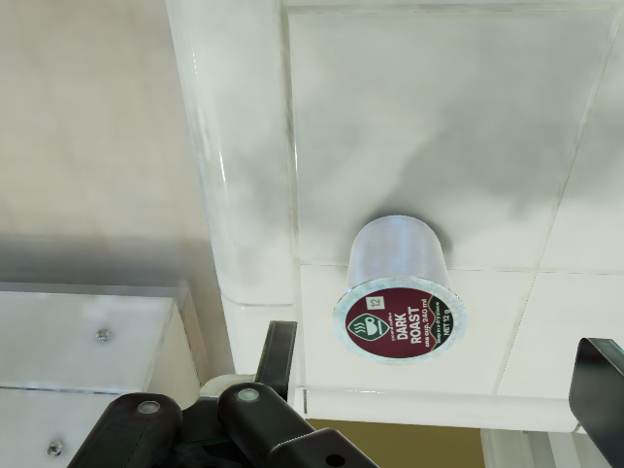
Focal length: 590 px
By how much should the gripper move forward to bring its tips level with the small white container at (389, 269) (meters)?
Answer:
0.051 m more.
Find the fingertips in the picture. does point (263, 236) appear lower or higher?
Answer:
In the picture, point (263, 236) appears higher than the fingertips.
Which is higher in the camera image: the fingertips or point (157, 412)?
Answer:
The fingertips are higher in the camera image.
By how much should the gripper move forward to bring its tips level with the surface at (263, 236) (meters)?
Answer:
0.094 m more.
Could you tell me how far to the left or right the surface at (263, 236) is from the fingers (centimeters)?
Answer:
From here, 5.8 cm to the left.
